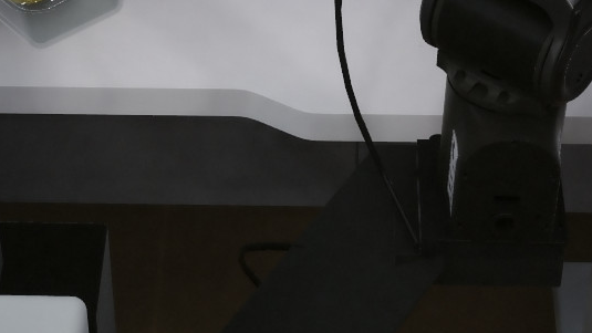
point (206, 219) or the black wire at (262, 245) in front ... black wire at (262, 245)
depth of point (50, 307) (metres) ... 1.08
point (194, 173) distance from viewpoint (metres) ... 2.25
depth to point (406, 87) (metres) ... 1.41
